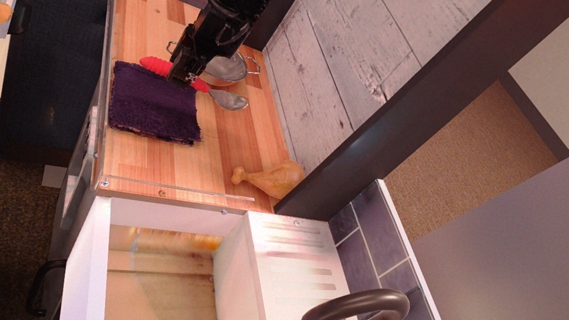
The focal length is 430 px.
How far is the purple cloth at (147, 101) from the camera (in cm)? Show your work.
True size ≈ 10.6 cm
Endpoints: (111, 93), (196, 112)
Apparent size = sqrt((196 - 111)^2 + (112 - 93)^2) = 87 px
Depth = focal length * true size / apparent size = 430 * 10.6 / 87 = 52.4 cm
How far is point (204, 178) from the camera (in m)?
0.489
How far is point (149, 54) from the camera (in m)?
0.571
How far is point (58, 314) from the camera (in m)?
0.615
